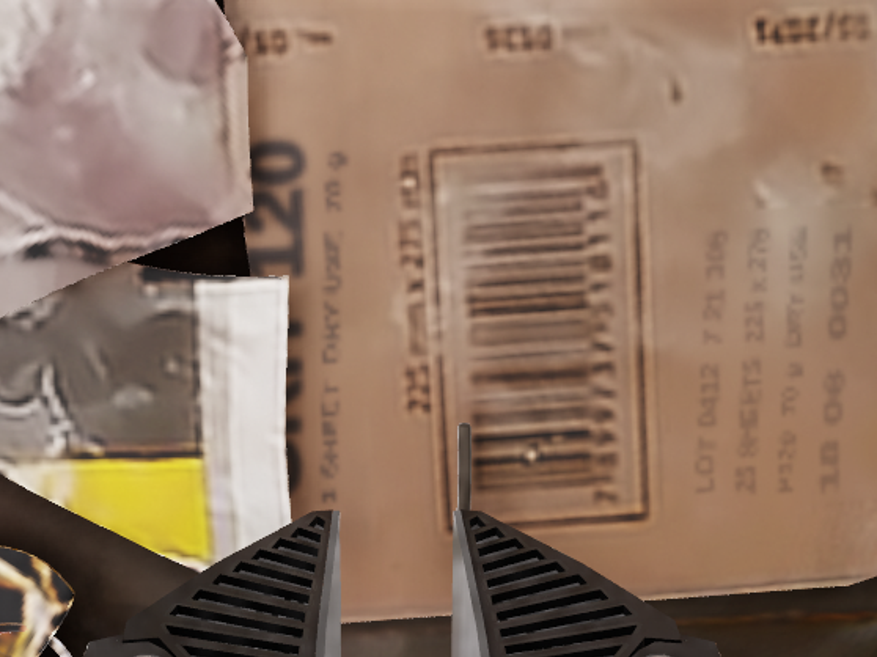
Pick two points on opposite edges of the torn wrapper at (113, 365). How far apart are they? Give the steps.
True size ~ 5.3 cm
Opposite edges: (113, 267), (115, 532)
Apparent size = sqrt((115 - 113)**2 + (532 - 267)**2) = 265 px
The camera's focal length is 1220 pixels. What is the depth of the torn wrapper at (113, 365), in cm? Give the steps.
Depth = focal length * true size / apparent size = 1220 * 5.3 / 265 = 24.4 cm
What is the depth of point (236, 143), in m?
0.223
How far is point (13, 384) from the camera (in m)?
0.233
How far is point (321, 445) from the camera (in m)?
0.236
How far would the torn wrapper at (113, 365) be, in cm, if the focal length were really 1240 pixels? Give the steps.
Depth = focal length * true size / apparent size = 1240 * 5.3 / 265 = 24.8 cm
